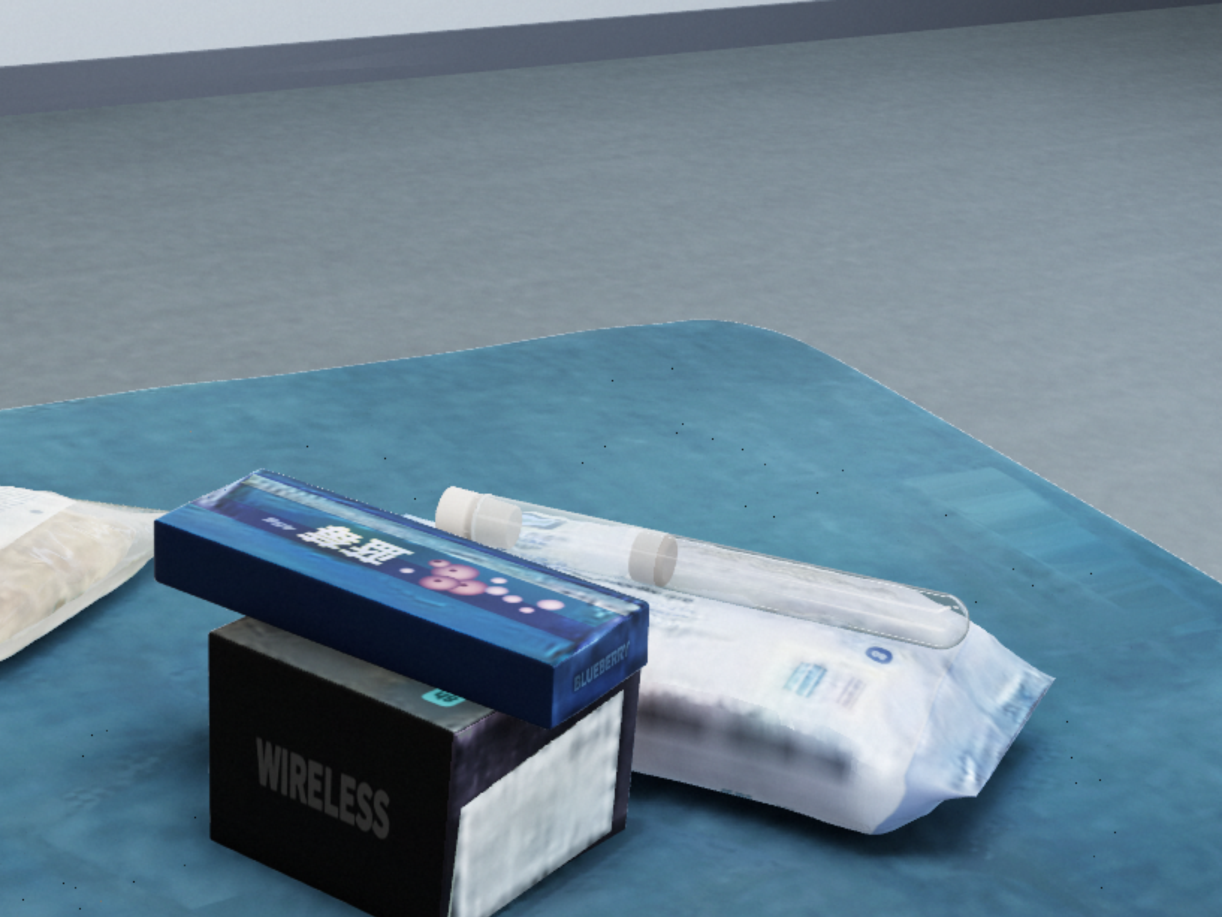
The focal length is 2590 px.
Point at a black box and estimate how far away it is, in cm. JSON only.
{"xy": [459, 790], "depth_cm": 79.7}
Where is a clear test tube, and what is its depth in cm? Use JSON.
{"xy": [929, 608], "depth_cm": 89.8}
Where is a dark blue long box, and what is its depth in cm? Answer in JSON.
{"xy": [549, 649], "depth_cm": 79.0}
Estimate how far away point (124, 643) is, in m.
0.988
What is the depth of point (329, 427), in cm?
120.3
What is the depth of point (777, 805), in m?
0.900
